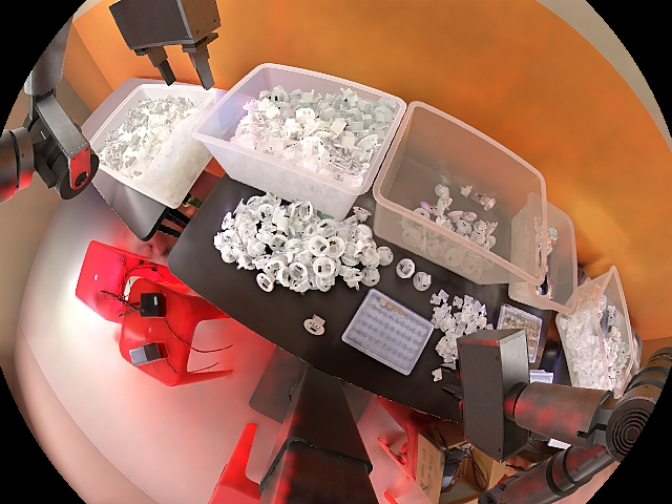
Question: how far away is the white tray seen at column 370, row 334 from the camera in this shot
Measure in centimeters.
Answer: 37

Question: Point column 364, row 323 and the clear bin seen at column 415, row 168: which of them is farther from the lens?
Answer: clear bin seen at column 415, row 168

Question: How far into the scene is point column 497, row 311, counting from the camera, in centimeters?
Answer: 40

